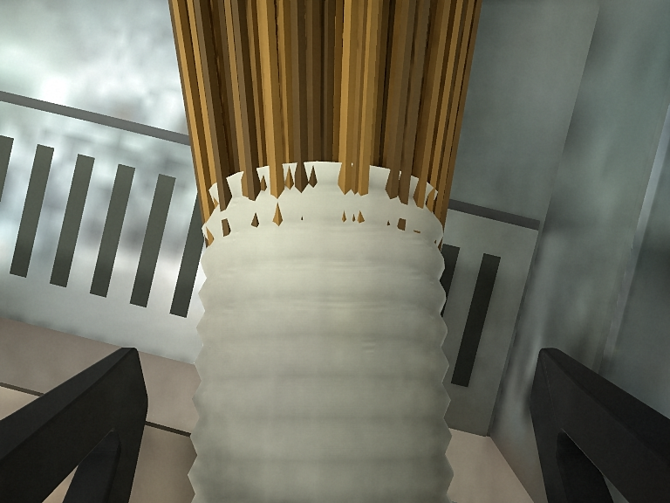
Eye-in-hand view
distance from camera to the spot at (314, 230) = 10 cm
the spot at (584, 9) range from camera = 18 cm
the spot at (288, 72) distance from lens = 10 cm
depth order the spot at (572, 215) vs the spot at (207, 148) - farther = The spot at (572, 215)
